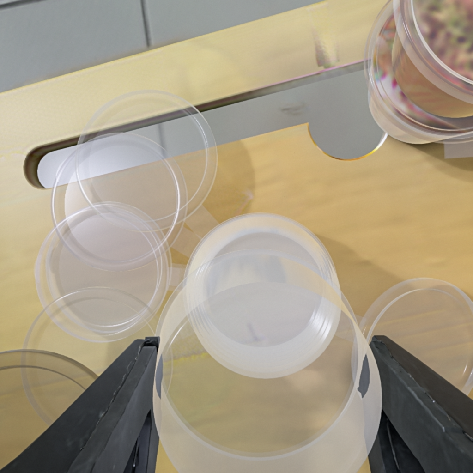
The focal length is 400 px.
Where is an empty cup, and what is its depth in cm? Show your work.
Position in the image: (261, 315)
Opposite edges: (156, 360), (375, 360)
Size in the image = 375 - 156 = 219 px
Real size ≈ 3.7 cm
Depth = focal length × real size / size in the image = 400 × 3.7 / 219 = 6.8 cm
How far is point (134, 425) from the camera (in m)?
0.064
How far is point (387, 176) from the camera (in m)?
0.157
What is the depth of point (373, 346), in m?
0.078
